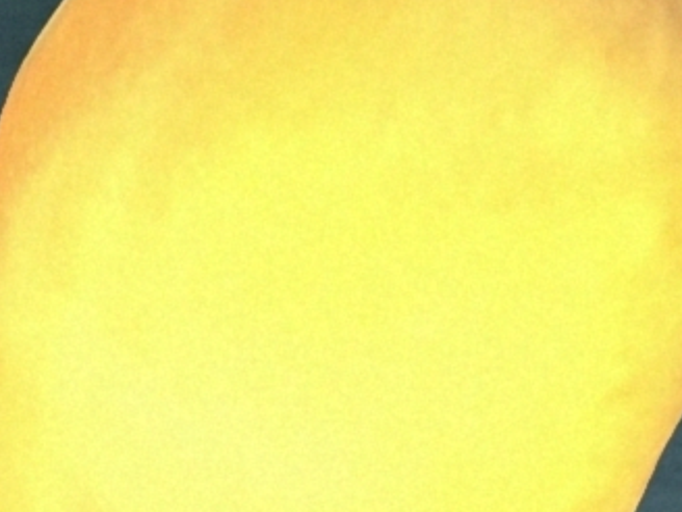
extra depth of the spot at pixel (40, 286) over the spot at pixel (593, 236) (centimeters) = 2.6
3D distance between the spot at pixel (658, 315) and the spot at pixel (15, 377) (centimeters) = 8.5
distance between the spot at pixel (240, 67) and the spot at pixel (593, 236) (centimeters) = 4.1
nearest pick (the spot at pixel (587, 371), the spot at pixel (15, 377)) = spot at pixel (587, 371)
